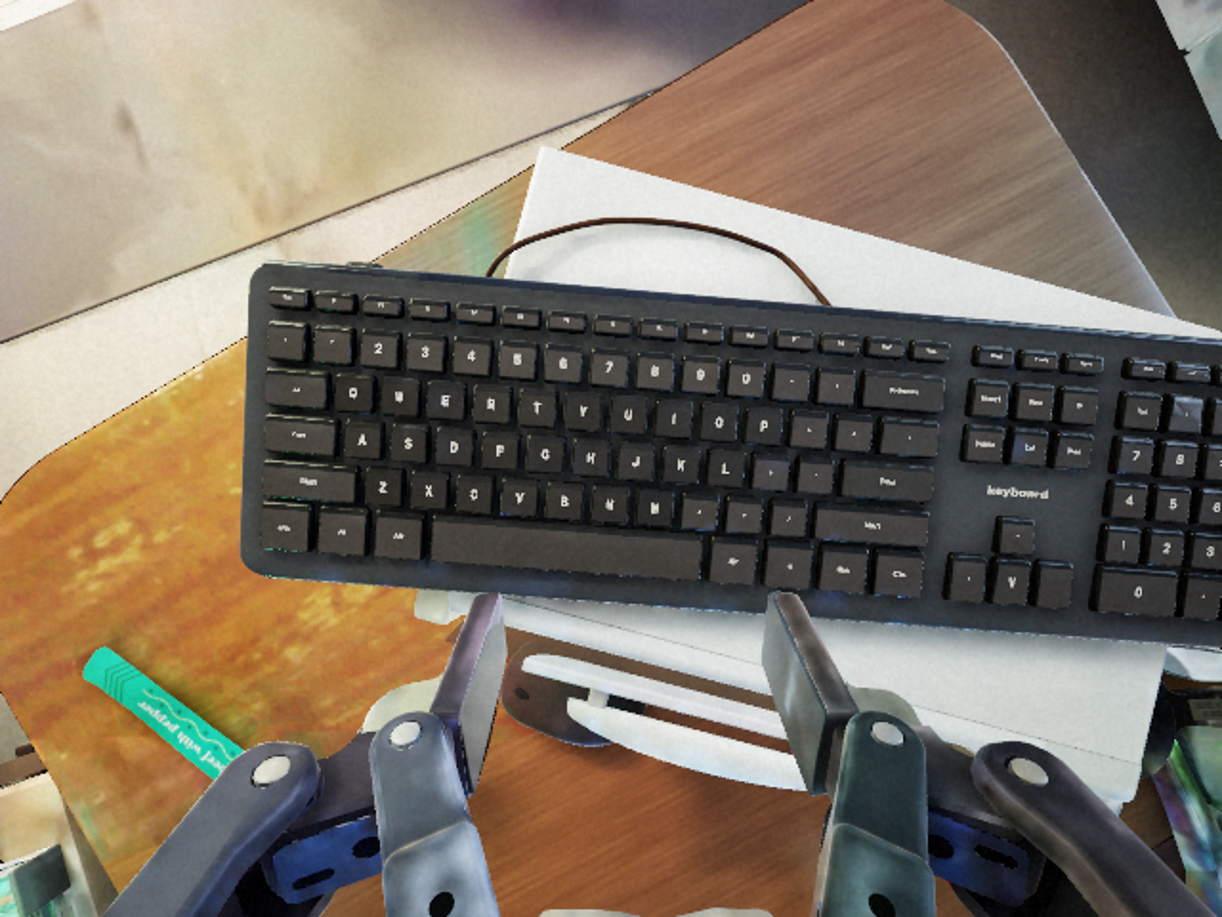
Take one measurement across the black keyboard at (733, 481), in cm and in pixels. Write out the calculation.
Physical span ≈ 13.5 cm
Opposite edges: (724, 611), (747, 298)
Span in the image = √((747 - 724)² + (611 - 298)²) = 314 px
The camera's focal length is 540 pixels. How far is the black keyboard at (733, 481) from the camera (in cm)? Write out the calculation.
Depth = focal length × physical span / span in the image = 540 × 13.5 / 314 = 23.2 cm
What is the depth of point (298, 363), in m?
0.230
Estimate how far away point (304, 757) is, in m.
0.085
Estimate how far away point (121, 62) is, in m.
1.223
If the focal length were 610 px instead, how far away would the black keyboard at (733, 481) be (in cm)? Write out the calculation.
Depth = focal length × physical span / span in the image = 610 × 13.5 / 314 = 26.2 cm
